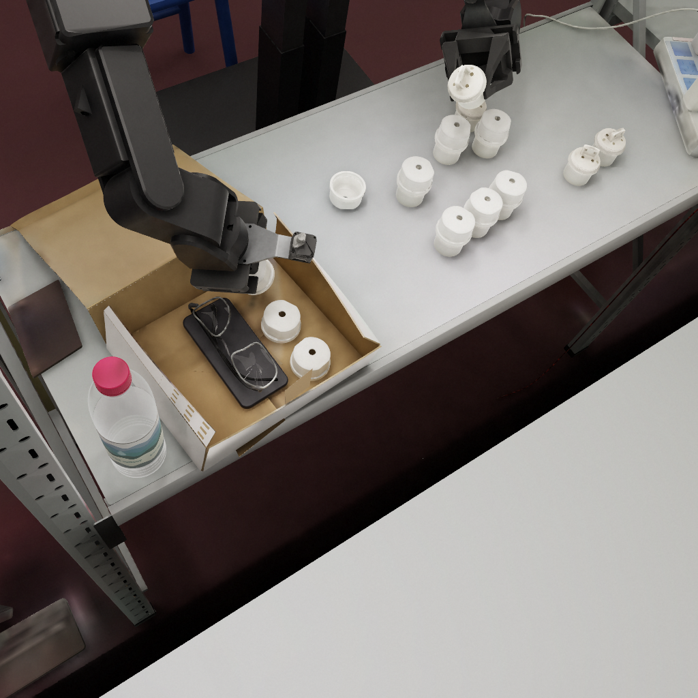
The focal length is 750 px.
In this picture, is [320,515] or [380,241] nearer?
[380,241]

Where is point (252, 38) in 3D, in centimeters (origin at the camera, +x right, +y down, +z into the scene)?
(-28.6, -92.2, 222.1)

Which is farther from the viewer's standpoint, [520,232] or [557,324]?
[557,324]

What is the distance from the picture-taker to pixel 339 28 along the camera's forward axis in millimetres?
1408

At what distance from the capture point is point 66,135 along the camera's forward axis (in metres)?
1.969

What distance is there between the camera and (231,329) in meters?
0.936

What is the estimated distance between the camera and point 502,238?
3.524 feet

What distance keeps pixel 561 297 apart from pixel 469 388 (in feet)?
1.254

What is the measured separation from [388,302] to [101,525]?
45.1 cm

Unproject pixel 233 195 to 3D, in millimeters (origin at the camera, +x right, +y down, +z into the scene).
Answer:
(-120, -160, 777)

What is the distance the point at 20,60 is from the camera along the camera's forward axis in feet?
6.772

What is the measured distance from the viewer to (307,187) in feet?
3.504

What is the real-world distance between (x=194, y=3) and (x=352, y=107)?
1.374 metres

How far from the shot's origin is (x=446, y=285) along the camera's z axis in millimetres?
1025

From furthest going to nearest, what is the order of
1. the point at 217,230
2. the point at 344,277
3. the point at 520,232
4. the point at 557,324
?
the point at 557,324
the point at 520,232
the point at 344,277
the point at 217,230

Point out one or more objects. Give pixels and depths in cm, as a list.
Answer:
- eyeglasses (251, 360): 89.0 cm
- clear water bottle (136, 426): 71.4 cm
- white lamp holder (459, 234): 99.2 cm

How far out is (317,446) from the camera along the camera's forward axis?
1.676 meters

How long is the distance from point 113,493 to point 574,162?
0.788 meters
